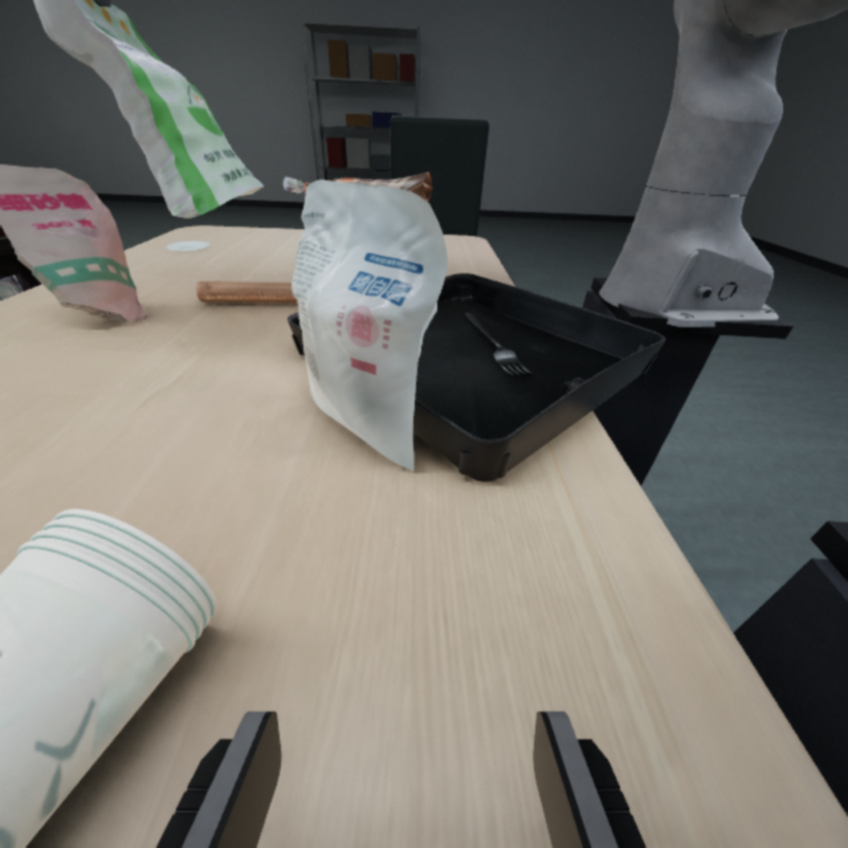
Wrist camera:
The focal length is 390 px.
lateral correction for the silver fork near (x=510, y=358) - Right by 0.096 m.
jaw alignment to pixel (x=183, y=104) - Left by 0.182 m; up by 0.272 m.
Vertical TCP aim correction toward the silver fork near (x=510, y=358) (wrist cam) - Up.
the white bag near (x=350, y=273) left or right of hand - Left.
